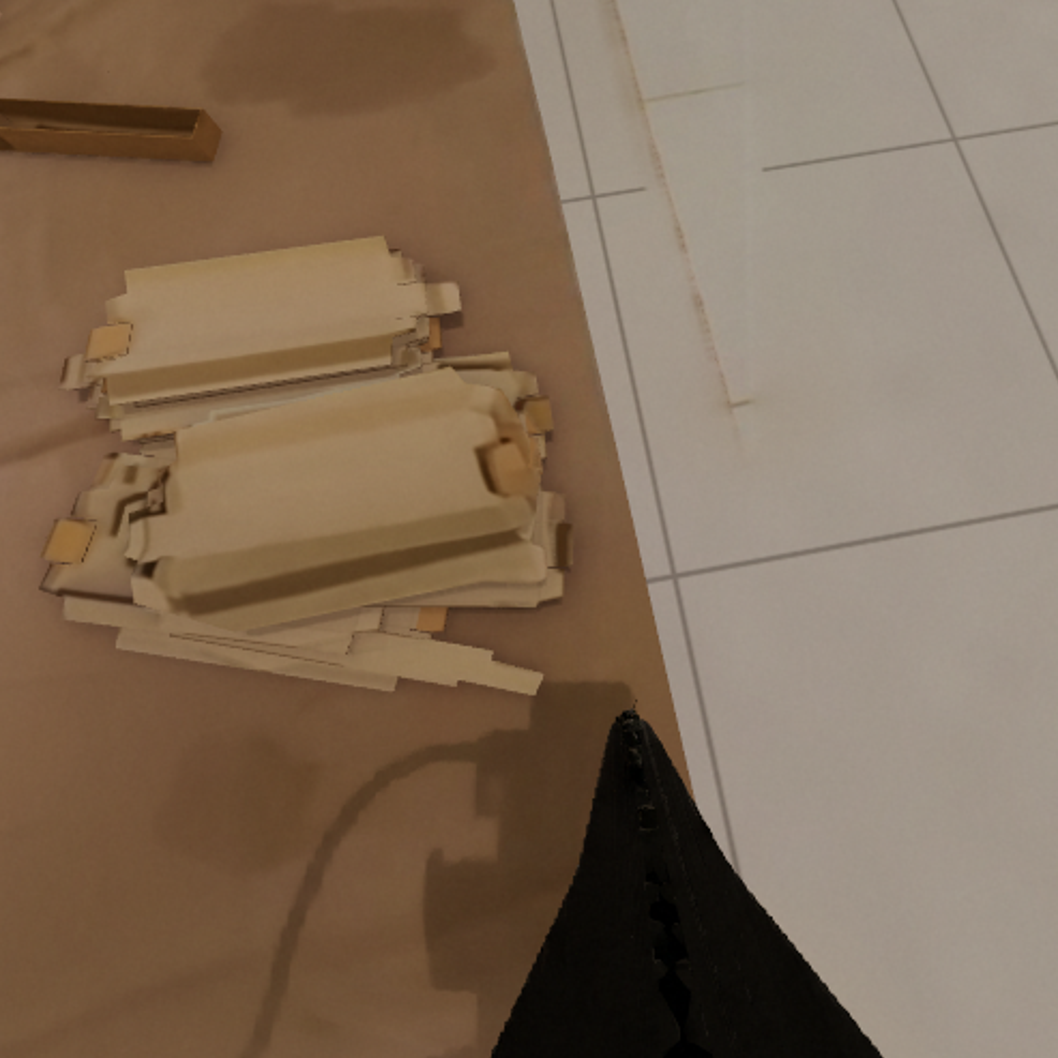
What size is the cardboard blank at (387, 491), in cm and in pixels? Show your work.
Physical span ≈ 18.3 cm
Edges: (128, 534), (532, 468)
Span in the image = √((532 − 128)² + (534 − 468)²) = 409 px
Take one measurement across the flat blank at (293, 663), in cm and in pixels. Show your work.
Physical span ≈ 13.3 cm
Edges: (118, 636), (396, 680)
Span in the image = √((396 − 118)² + (680 − 636)²) = 281 px
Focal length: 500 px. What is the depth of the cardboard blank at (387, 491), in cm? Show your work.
Distance from the camera = focal length × physical span / span in the image = 500 × 18.3 / 409 = 22.4 cm
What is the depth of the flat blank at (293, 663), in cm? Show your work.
Distance from the camera = focal length × physical span / span in the image = 500 × 13.3 / 281 = 23.7 cm
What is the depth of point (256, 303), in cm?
25.7
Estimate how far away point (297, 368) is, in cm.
23.8
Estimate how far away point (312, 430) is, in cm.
23.0
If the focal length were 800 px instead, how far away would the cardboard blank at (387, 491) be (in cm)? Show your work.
Distance from the camera = focal length × physical span / span in the image = 800 × 18.3 / 409 = 35.8 cm
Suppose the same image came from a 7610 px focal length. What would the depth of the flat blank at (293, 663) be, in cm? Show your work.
Distance from the camera = focal length × physical span / span in the image = 7610 × 13.3 / 281 = 360.2 cm
